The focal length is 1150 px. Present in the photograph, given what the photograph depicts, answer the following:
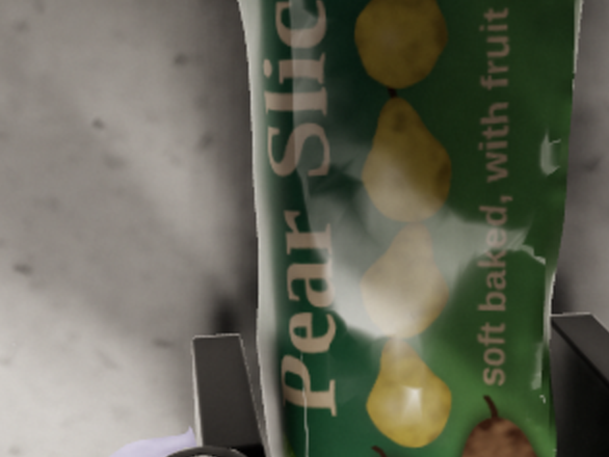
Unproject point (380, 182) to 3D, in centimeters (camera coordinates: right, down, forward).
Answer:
(0.9, -0.5, 13.8)

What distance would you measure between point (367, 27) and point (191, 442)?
5.3 cm

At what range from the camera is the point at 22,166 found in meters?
0.157

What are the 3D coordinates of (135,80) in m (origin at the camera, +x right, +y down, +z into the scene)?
(-0.023, -0.020, 0.156)

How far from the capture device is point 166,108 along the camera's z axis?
0.517 feet

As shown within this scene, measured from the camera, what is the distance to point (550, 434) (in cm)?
14.9

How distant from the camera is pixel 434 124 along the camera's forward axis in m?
0.136

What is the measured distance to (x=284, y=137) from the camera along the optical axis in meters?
0.137

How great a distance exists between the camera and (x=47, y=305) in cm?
16.4

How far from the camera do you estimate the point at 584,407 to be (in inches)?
6.05

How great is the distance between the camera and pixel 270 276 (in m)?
0.146

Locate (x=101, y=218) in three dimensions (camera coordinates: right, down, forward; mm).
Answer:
(-29, -1, 161)

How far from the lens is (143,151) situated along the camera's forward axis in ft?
0.522
